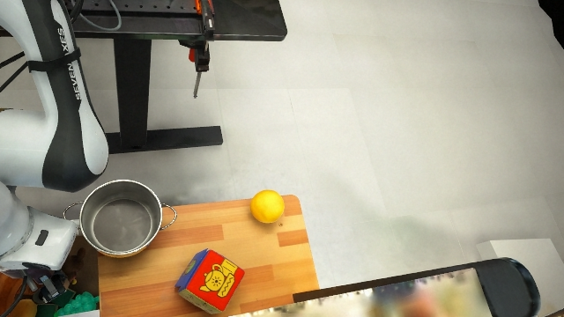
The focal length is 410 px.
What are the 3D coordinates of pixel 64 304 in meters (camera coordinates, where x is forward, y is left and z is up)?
(0.721, 0.384, -0.258)

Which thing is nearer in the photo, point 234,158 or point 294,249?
point 294,249

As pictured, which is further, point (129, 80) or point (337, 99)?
point (337, 99)

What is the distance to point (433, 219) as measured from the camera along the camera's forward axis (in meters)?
1.686

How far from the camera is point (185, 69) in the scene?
5.199 ft

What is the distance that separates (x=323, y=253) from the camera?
1.469 meters

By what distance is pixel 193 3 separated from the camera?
0.810 m

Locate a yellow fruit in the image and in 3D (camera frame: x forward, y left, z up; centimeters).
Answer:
(262,210), at (78.3, 3.8, -9.9)

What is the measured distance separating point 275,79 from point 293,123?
0.211 m

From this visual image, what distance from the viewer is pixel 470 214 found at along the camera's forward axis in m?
1.761

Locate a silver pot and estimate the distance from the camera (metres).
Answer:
(132, 211), 0.750 metres

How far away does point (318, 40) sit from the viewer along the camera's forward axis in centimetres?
187.5

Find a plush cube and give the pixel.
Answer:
(218,282)

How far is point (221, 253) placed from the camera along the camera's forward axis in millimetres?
774

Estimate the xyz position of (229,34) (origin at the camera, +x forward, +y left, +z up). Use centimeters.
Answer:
(82.4, 10.6, 25.0)

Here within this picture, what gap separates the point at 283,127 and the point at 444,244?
809mm

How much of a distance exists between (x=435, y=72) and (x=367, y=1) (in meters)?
0.507

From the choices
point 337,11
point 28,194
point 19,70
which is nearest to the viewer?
point 19,70

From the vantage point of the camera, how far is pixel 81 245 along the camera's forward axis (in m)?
0.781

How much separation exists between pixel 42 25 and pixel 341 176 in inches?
51.49
